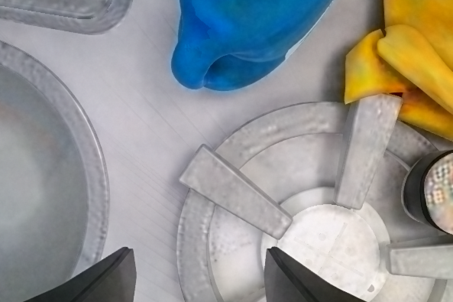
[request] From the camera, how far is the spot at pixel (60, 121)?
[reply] About 259 mm
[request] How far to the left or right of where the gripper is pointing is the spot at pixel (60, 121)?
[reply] Left: 76 mm
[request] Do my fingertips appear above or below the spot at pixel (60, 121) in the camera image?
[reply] Below
